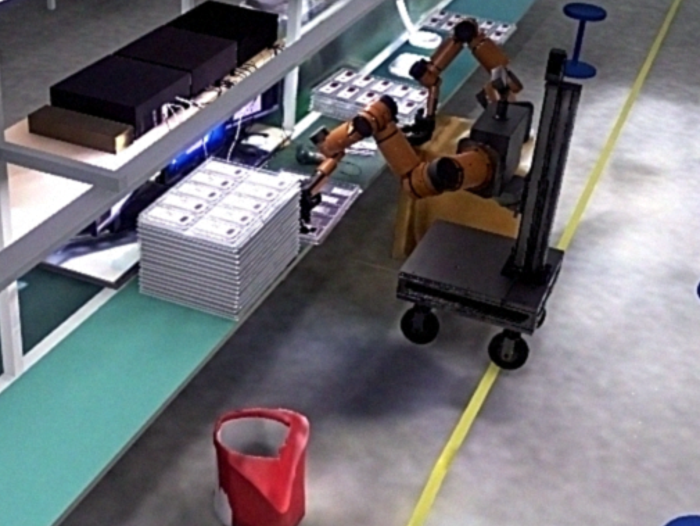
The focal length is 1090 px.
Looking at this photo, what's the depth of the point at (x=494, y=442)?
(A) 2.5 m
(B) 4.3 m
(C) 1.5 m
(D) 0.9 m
(B) 4.3 m
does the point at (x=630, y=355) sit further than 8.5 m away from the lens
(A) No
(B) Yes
(A) No
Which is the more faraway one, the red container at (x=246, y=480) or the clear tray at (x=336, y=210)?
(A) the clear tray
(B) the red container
(A) the clear tray
